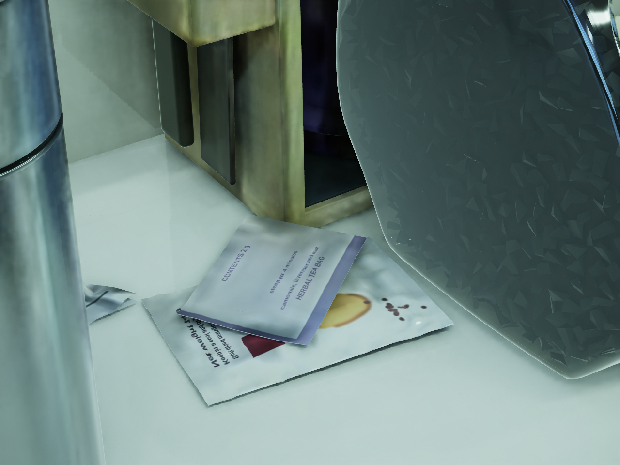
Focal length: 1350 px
sensor-to-pixel <407, 342> distance (millimetres) = 557
the dark grey slab at <209, 111> distance to camera (millimetres) = 618
pixel <513, 359> depth from viewpoint (millimetres) = 547
pixel <8, 96> depth value (millimetres) = 343
range pixel <407, 342> to the dark grey slab at <209, 111> (millimetres) = 146
pixel <513, 359> → pixel <269, 440> length (millimetres) = 108
pixel <196, 397>–pixel <8, 96> distance (millimetres) = 214
pixel <103, 371> distance from pixel <316, 452> (millimetres) = 98
